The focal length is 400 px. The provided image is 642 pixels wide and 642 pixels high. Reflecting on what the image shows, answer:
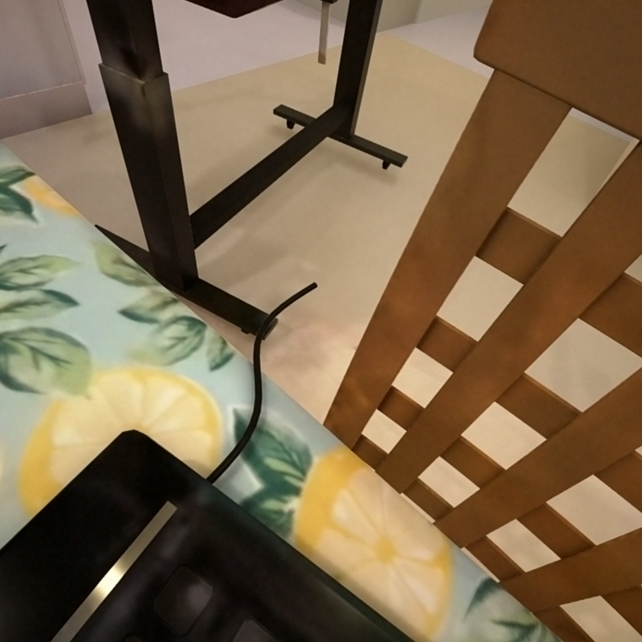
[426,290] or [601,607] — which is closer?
[426,290]

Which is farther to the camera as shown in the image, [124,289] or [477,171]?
[124,289]

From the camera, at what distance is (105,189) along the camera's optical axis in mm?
1395

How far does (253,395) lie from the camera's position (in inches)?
7.49

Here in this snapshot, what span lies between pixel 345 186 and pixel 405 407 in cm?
150.1

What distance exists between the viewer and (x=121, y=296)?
0.21 meters

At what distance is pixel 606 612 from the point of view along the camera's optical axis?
81.4cm

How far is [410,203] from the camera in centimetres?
162.3

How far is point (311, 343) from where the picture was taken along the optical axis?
1.12 meters

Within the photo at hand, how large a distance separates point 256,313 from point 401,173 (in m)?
1.07

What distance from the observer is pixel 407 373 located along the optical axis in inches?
43.64

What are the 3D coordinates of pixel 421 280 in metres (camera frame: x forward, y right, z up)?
(0.202, 0.051, 0.021)

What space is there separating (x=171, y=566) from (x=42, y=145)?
1.84 m

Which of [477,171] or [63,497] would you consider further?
[477,171]

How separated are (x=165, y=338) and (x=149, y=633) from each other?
0.415 ft

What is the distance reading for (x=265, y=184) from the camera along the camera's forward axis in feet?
4.05

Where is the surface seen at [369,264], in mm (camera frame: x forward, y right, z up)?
(1362, 169, 195)

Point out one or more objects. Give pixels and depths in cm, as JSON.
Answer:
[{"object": "chair", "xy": [546, 29], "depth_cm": 13.8}]
